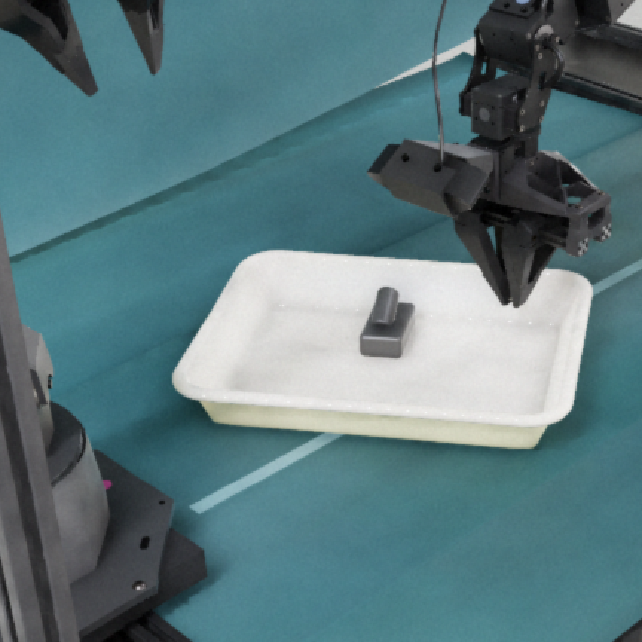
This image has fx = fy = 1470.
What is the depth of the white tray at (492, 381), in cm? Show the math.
True size: about 29.1 cm
Opposite edges: (199, 331), (579, 362)
Size in the image = sqrt((579 - 199)^2 + (362 - 331)^2) = 381 px
Depth = focal length * true size / size in the image = 1470 * 29.1 / 381 = 112.3 cm
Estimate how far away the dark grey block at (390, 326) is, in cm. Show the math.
True size: about 3.6 cm
Opposite edges: (368, 318), (410, 334)
Size in the image = sqrt((410 - 368)^2 + (334 - 318)^2) = 45 px
Depth = focal length * true size / size in the image = 1470 * 3.6 / 45 = 117.6 cm
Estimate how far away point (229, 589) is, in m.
0.93
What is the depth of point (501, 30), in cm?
103.7
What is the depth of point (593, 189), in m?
1.08
